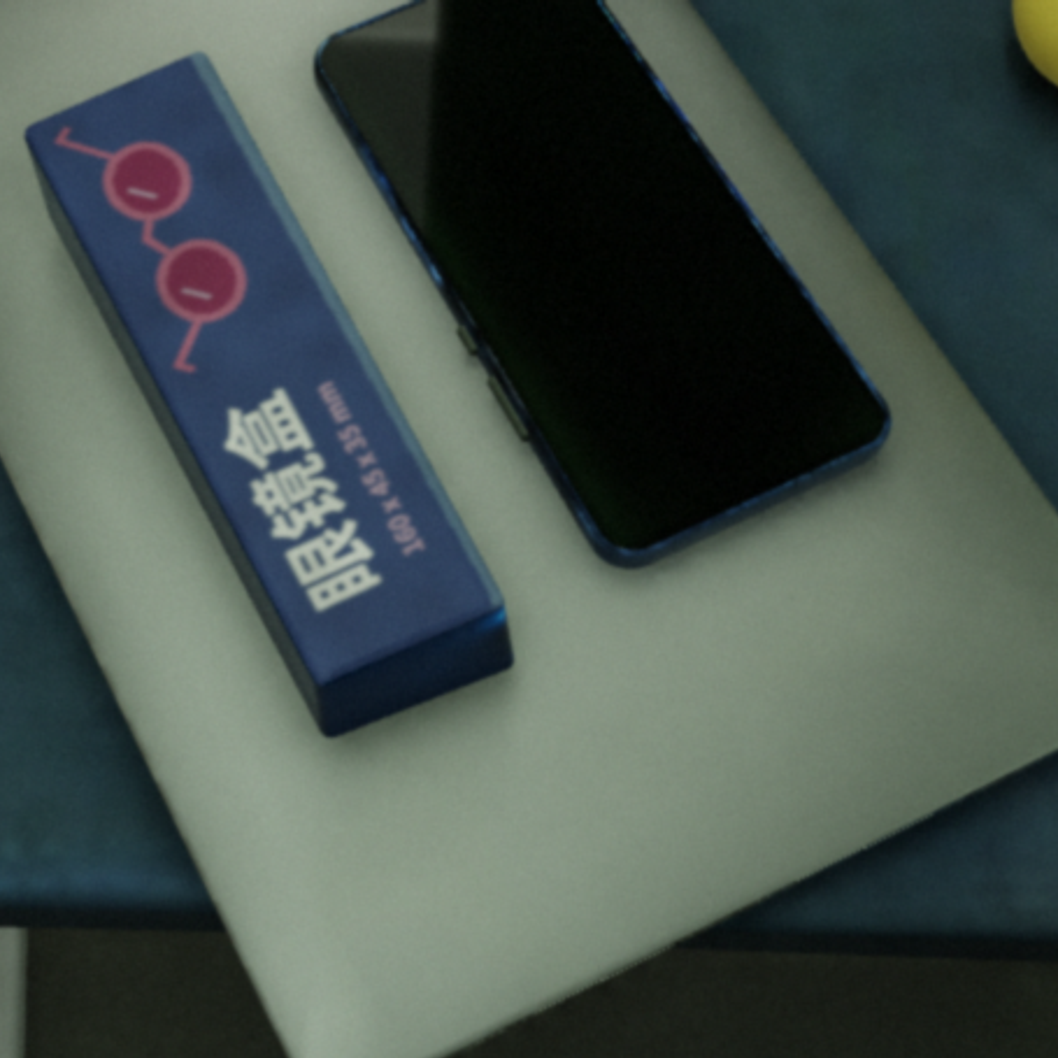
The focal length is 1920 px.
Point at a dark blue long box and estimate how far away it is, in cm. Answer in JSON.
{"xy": [333, 461], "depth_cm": 40.5}
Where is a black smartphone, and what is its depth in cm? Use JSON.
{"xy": [735, 422], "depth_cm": 43.6}
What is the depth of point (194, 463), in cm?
41.5
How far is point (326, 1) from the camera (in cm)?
50.1
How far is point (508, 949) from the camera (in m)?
0.40
